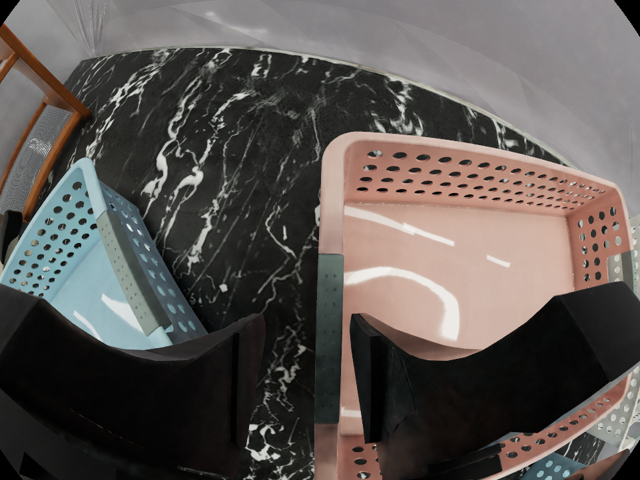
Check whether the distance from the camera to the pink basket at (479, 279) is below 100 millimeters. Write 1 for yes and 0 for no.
0
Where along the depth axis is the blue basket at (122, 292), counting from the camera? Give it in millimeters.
The estimated depth of the blue basket at (122, 292) from the camera is 189 millimeters.
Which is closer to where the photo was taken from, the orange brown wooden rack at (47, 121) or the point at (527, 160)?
Between the orange brown wooden rack at (47, 121) and the point at (527, 160), the one closer to the camera is the point at (527, 160).
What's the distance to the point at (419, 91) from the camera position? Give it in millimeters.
The estimated depth of the point at (419, 91) from the camera is 235 millimeters.
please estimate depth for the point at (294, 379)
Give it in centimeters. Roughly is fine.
The distance between the lens and the point at (294, 379) is 18 centimeters.
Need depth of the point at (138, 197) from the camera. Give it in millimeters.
From where the picture was taken, the point at (138, 197) is about 210 millimeters away.
